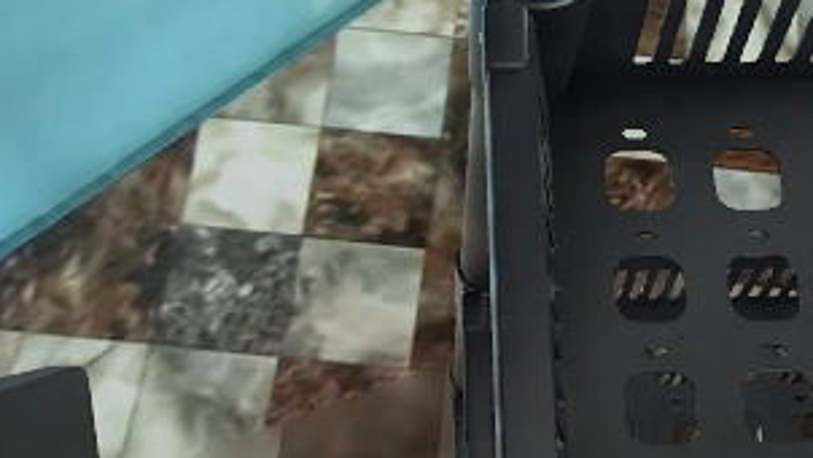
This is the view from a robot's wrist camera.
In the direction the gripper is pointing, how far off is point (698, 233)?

Close to 0.09 m.

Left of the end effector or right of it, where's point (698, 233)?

Right, no doubt.

